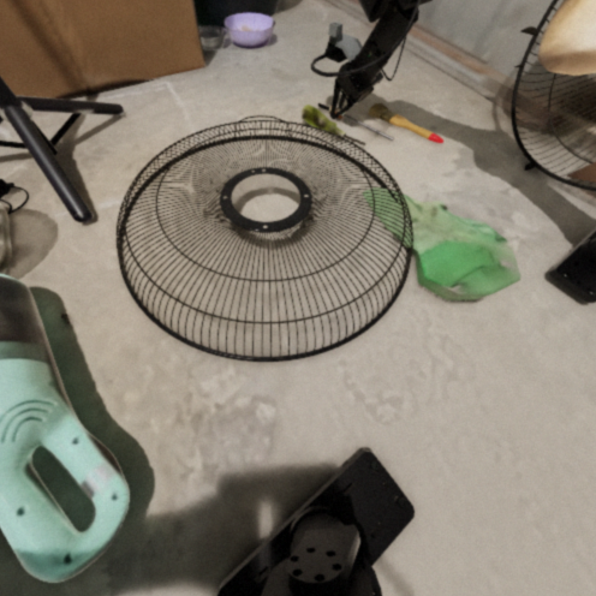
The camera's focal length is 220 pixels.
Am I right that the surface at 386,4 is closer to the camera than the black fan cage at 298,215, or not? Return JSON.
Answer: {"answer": false}
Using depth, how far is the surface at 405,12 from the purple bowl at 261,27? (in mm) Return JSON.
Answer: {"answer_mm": 681}
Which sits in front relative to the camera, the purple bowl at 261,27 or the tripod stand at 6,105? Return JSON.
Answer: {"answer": "tripod stand"}
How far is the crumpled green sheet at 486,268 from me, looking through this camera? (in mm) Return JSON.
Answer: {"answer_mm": 380}
